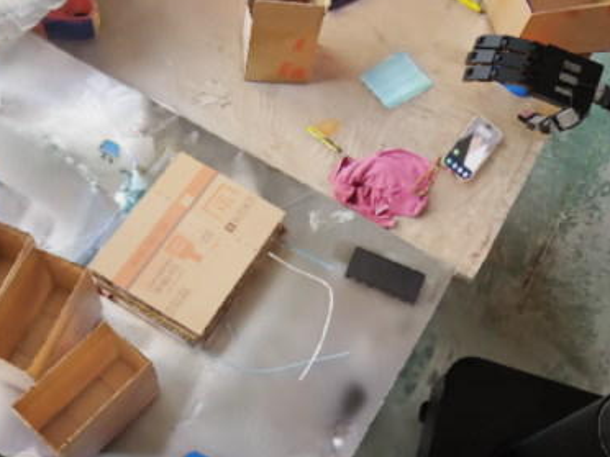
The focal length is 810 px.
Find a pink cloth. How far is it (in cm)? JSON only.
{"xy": [377, 187], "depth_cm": 181.5}
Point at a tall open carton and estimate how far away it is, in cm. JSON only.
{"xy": [299, 7], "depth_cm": 166.7}
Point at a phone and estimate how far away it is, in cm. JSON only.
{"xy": [484, 136], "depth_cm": 192.6}
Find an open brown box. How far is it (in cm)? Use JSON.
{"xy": [41, 413], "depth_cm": 144.6}
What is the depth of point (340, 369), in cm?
162.2
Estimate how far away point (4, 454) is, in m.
1.478
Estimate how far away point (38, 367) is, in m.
1.377
